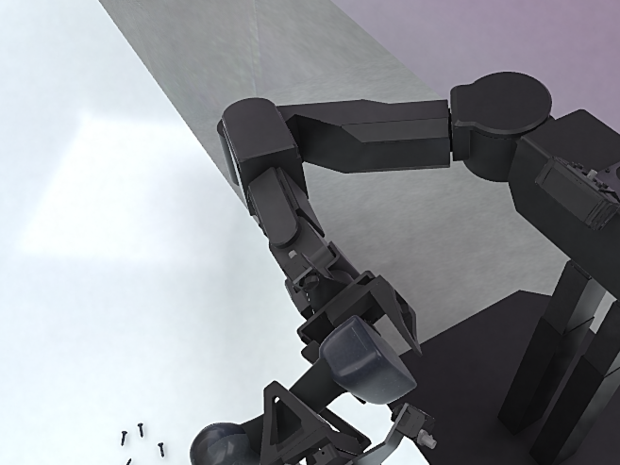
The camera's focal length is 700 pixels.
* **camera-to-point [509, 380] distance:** 151 cm.
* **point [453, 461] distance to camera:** 138 cm.
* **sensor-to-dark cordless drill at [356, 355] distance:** 62 cm.
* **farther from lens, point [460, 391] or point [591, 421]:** Point [460, 391].
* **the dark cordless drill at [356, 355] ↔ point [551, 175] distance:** 33 cm.
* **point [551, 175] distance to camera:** 78 cm.
